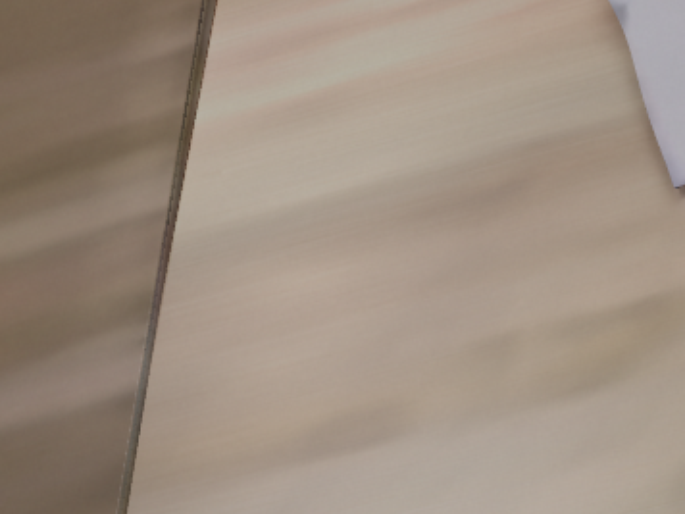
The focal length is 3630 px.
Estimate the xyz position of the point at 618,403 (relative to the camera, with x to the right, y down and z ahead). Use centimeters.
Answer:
(12.2, 6.4, 160.2)

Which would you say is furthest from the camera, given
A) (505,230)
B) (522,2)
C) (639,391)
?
(522,2)

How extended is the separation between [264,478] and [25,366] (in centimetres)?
18.3

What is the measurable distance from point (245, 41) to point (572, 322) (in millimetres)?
344

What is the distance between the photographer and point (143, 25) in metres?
1.967

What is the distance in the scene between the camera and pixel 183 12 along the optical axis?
6.431ft

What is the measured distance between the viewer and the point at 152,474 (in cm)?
170.3

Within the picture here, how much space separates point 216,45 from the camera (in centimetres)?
193.2

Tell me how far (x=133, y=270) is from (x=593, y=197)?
0.249m

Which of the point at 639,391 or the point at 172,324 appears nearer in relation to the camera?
the point at 639,391

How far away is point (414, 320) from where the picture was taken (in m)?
1.701

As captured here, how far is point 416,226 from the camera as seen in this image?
5.744ft

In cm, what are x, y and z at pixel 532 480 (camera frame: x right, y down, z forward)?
(8.3, 9.8, 159.0)

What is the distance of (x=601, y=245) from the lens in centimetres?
168.3

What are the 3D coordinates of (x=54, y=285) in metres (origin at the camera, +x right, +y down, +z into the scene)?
(-0.145, 0.015, 1.834)

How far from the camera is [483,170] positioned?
5.772 ft

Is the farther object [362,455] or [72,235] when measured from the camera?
[72,235]

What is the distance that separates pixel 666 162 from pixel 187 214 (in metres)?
0.271

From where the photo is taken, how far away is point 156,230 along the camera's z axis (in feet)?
6.007

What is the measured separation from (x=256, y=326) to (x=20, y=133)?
25.6 centimetres

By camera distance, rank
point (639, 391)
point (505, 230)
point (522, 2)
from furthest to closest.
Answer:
point (522, 2)
point (505, 230)
point (639, 391)

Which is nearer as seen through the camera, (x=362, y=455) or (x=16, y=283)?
(x=362, y=455)

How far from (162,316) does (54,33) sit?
272 mm
